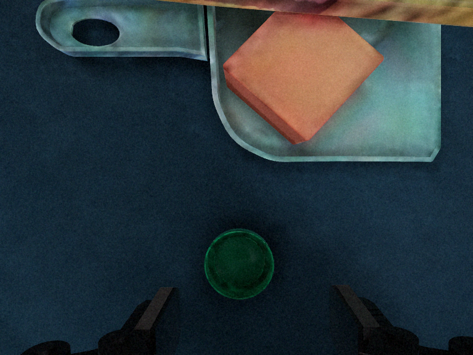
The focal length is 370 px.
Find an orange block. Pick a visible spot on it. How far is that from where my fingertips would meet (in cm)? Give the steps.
Where the fingertips would meet: pixel (254, 311), depth ≈ 14.7 cm
Orange block: pixel (328, 64), depth ≈ 16.1 cm
Ahead = object depth − fingertip depth = 16.1 − 14.7 = 1.4 cm
Right of the fingertips ≈ 3.3 cm
Down from the fingertips ≈ -10.1 cm
Straight-line distance = √(ahead² + right² + down²) = √(1.4² + 3.3² + (-10.1)²) = 10.7 cm
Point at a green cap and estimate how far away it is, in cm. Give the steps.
Position in the image: (229, 273)
Edges: (239, 228), (239, 299)
Apparent span = 299 − 228 = 71 px
Physical span ≈ 4.0 cm
Depth = focal length × physical span ÷ apparent span = 370 × 4.0 ÷ 71 = 20.8 cm
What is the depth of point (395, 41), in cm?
20.4
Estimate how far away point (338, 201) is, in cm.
21.2
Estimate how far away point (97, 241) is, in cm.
21.6
